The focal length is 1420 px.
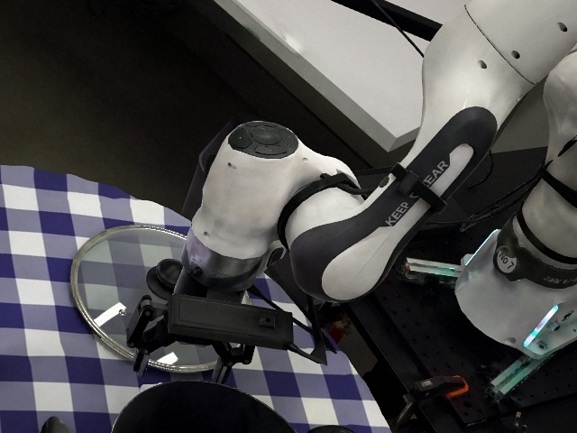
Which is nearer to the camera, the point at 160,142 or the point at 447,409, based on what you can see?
the point at 447,409

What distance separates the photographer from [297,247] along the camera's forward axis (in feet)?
4.75

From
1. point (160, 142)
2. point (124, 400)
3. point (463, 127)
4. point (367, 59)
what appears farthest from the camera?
point (160, 142)

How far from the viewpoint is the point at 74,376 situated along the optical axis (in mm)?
1669

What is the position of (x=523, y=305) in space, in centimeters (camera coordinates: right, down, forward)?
(31.2, 11.8, 189.2)

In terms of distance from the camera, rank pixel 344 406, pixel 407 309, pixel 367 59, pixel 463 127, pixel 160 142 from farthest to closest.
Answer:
1. pixel 160 142
2. pixel 367 59
3. pixel 407 309
4. pixel 344 406
5. pixel 463 127

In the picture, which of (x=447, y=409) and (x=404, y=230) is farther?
(x=447, y=409)

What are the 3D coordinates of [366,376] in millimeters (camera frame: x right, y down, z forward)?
(112, 229, 2039)

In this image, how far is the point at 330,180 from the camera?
1.49m

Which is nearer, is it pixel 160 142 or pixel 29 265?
pixel 29 265

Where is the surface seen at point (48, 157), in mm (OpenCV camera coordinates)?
(-513, -126, 3037)

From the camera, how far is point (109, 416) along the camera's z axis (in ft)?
5.41

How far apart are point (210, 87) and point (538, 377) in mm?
1656

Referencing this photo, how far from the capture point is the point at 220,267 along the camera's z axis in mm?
1508

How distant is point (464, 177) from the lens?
143.2 centimetres

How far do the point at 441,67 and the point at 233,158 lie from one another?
230 millimetres

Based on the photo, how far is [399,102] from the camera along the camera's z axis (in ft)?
7.67

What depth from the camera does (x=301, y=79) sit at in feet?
10.97

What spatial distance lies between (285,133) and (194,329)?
22.4 cm

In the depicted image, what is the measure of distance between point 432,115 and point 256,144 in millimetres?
181

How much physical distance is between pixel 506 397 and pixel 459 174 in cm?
57.4

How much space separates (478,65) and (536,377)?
68.6 cm

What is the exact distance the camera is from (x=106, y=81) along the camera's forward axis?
3.30 meters
